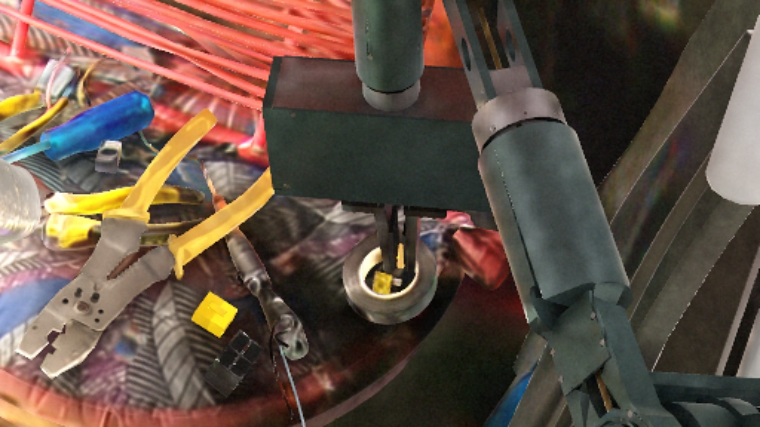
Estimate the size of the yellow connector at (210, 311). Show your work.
Physical size ≈ 2.3 cm
Opposite edges: (200, 305), (229, 324)
Size in pixels = √((229 − 200)² + (324 − 305)²) = 35 px
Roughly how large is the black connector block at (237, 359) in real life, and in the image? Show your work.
Physical size ≈ 4.1 cm
Opposite edges: (215, 388), (253, 340)
Size in pixels = √((253 − 215)² + (388 − 340)²) = 61 px
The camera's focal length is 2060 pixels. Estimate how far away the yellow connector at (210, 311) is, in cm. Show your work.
Distance = focal length × physical size ÷ size in pixels = 2060 × 2.3 ÷ 35 = 135.4 cm
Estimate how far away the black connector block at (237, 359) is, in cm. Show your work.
Distance = focal length × physical size ÷ size in pixels = 2060 × 4.1 ÷ 61 = 138.5 cm
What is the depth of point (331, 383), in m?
1.347
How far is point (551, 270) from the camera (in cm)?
98.8
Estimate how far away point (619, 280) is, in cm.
98.9
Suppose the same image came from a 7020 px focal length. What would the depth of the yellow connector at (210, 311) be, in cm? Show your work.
Distance = focal length × physical size ÷ size in pixels = 7020 × 2.3 ÷ 35 = 461.3 cm
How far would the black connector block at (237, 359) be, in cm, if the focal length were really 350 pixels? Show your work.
Distance = focal length × physical size ÷ size in pixels = 350 × 4.1 ÷ 61 = 23.5 cm
